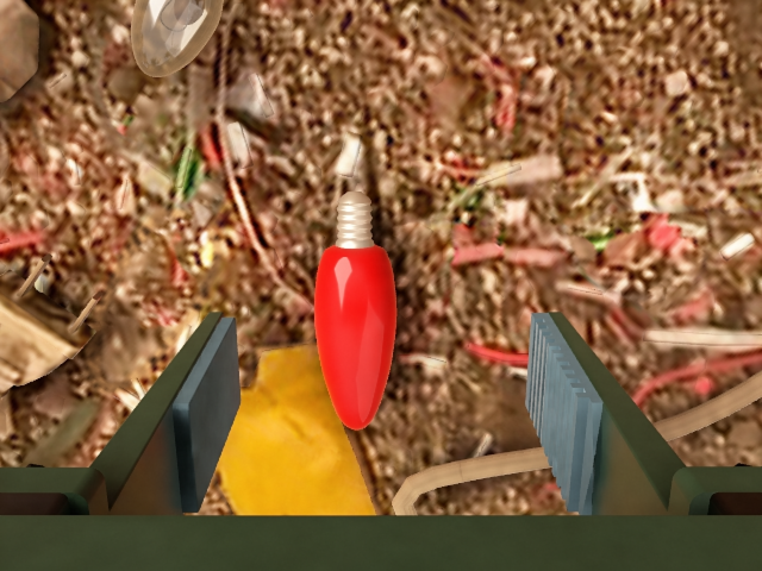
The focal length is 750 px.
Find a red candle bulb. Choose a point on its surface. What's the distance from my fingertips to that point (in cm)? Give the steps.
Where the fingertips would meet: pixel (385, 360), depth: about 18.0 cm
Red candle bulb: pixel (360, 377), depth: about 21.4 cm
Ahead = object depth - fingertip depth = 21.4 - 18.0 = 3.4 cm
Right of the fingertips: about -0.7 cm
Down from the fingertips: about 0.8 cm
Straight-line distance = sqrt(ahead^2 + right^2 + down^2) = sqrt(3.4^2 + (-0.7)^2 + 0.8^2) = 3.6 cm
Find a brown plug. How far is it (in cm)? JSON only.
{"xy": [44, 343], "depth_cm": 22.1}
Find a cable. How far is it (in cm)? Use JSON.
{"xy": [417, 482], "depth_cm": 23.8}
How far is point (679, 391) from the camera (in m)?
0.243
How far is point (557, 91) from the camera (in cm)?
21.4
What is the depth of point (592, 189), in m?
0.222
